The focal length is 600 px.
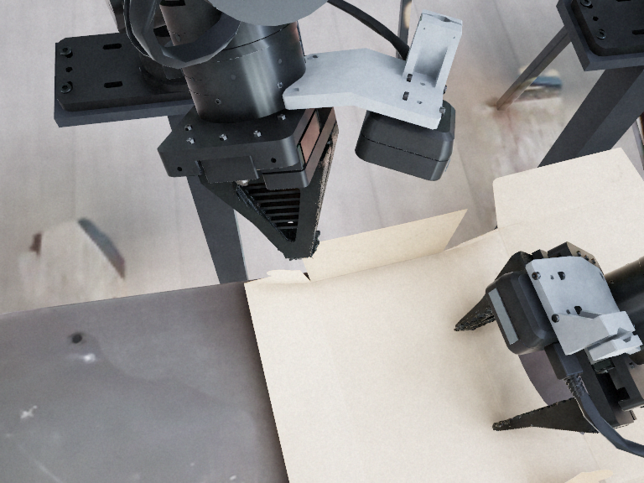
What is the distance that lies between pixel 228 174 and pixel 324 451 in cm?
21.3

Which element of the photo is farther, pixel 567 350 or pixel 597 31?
pixel 597 31

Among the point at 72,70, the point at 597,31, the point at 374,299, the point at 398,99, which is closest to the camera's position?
the point at 398,99

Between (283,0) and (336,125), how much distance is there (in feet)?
0.44

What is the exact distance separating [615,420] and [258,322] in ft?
0.76

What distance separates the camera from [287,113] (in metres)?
0.27

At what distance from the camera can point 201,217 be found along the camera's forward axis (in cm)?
71.8

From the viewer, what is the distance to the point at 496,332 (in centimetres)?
44.4

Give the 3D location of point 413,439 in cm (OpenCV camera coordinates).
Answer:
(6.2, 13.3, 40.6)

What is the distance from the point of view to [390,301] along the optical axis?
449 millimetres

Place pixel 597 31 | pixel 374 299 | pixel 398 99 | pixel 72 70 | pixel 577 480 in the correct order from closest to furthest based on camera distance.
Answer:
pixel 398 99
pixel 577 480
pixel 374 299
pixel 72 70
pixel 597 31

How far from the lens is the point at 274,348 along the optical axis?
1.385 ft

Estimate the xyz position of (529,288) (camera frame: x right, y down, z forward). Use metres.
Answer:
(0.110, 0.025, 0.319)

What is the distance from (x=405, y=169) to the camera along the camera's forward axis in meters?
0.27

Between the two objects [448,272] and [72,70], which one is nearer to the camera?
[448,272]

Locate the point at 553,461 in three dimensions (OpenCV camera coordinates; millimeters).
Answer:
(155, 148, 407)

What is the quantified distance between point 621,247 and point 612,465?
16.3 centimetres

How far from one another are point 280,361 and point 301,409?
3.6cm

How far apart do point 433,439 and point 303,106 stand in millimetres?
254

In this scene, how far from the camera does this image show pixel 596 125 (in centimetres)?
68.2

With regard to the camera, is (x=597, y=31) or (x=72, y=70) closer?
(x=72, y=70)

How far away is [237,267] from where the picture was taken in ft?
2.86

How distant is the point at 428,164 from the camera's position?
26.6 cm
